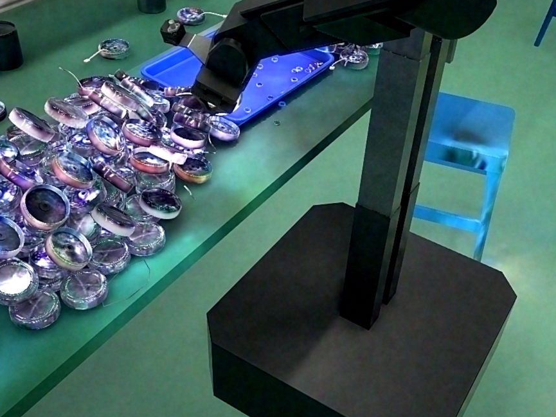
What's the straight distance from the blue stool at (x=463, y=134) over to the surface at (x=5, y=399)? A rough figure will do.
142 cm.
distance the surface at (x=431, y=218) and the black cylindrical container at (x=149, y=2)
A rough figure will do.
100 cm.
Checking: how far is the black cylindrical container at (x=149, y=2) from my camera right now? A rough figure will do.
158 cm.
